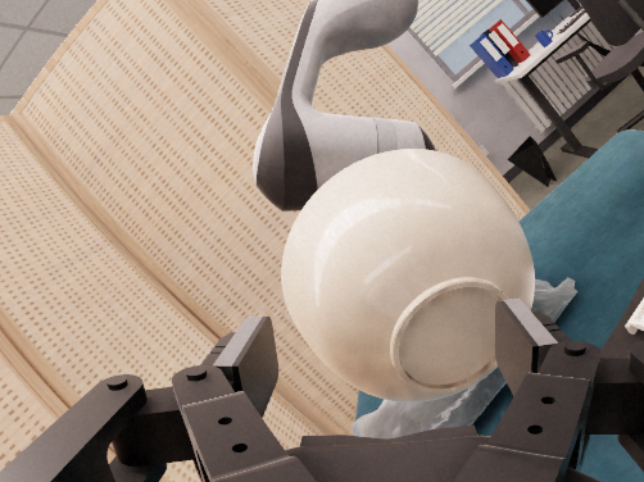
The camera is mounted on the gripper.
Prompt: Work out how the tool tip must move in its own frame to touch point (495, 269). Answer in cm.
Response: right: 4.1 centimetres, up: 1.3 centimetres and forward: 3.1 centimetres

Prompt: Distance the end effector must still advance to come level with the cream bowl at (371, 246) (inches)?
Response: 1.2 inches

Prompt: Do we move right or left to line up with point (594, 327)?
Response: right

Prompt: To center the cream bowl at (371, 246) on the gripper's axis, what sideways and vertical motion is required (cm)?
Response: left: 0.5 centimetres and up: 2.2 centimetres

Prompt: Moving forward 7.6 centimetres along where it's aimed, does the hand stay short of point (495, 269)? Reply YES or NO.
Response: NO

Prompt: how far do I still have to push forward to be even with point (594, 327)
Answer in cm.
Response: 33.8 centimetres

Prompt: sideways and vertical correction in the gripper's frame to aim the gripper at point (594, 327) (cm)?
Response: right: 24.5 centimetres and down: 14.7 centimetres

